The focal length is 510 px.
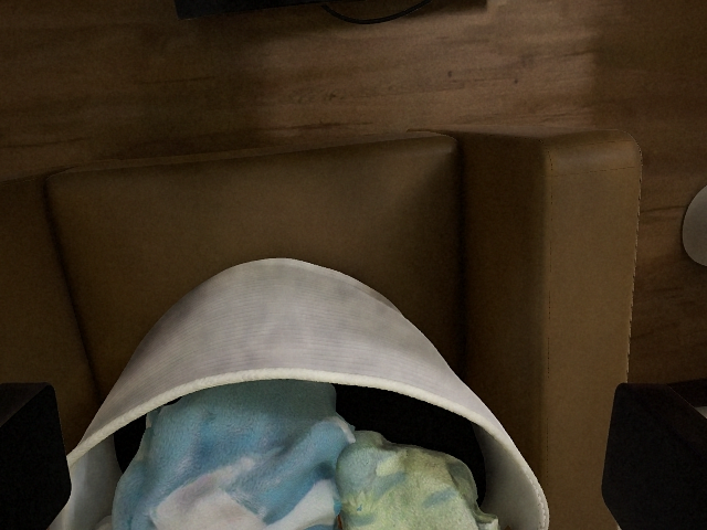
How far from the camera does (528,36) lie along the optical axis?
1.110m

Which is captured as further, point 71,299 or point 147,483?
point 71,299

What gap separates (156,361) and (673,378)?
1.437m

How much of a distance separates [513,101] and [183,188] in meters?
0.797

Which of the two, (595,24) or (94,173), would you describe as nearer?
(94,173)

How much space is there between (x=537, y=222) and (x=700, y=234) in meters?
0.997

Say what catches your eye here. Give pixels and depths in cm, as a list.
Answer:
- white basket [270,339]: 41.9 cm

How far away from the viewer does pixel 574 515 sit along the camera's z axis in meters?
0.578

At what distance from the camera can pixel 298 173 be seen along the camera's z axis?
0.686m

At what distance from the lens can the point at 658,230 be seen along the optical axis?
127.5 centimetres

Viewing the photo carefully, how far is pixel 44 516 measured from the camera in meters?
0.075

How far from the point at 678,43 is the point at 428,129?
2.346 ft

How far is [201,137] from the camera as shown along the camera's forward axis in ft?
3.549

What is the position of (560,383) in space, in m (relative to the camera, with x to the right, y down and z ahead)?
(0.216, 0.124, 0.529)

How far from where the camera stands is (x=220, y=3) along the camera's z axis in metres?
0.929

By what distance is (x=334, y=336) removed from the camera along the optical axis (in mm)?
444

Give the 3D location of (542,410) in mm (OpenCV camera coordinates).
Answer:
(202, 155, 542)

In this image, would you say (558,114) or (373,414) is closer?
(373,414)
